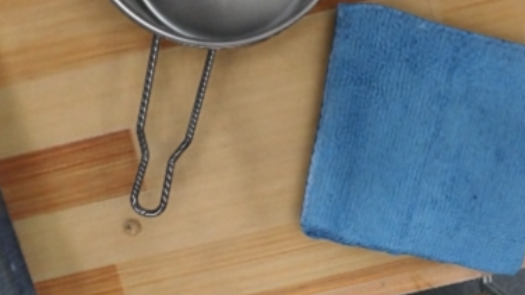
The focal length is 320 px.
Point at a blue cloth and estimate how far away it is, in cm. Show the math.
Pixel: (404, 162)
Endpoints: (413, 255), (460, 29)
Apparent size = √((460 - 413)² + (255 - 29)²) = 231 px
Real size ≈ 10.2 cm
Depth = focal length · real size / apparent size = 320 · 10.2 / 231 = 14.1 cm
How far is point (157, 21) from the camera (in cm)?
13.7
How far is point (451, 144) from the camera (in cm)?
14.1
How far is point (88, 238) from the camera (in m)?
0.15
